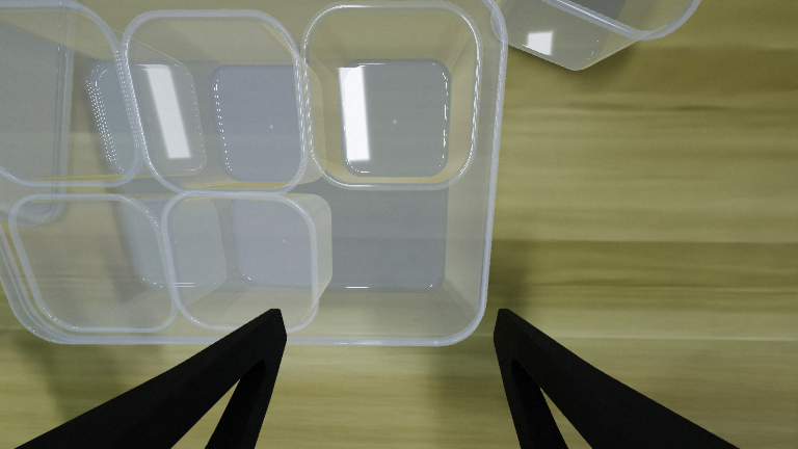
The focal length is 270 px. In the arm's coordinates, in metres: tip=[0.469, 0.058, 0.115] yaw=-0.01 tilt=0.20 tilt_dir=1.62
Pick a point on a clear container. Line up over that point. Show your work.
Clear container: pixel (228, 71)
Going straight down, the gripper lands at: (397, 227)
Gap right in the image ≈ -0.115 m
Gap up in the image ≈ 0.110 m
Image right, in the arm's axes = (cos(yaw), sin(yaw)) = (cos(-0.01), sin(-0.01)) = (1.000, -0.010)
Image up, in the arm's axes = (-sin(yaw), cos(yaw)) = (0.010, 1.000)
Move = gap right · image right + gap up · image up = -0.115 · (1.000, -0.010) + 0.110 · (0.010, 1.000) = (-0.114, 0.111) m
New position = tip + move = (0.469, 0.058) + (-0.114, 0.111) = (0.355, 0.169) m
Length of the move = √((-0.114)² + 0.111²) = 0.159 m
Lined up before the move (within 0.02 m)? 0.159 ≥ 0.02, so no
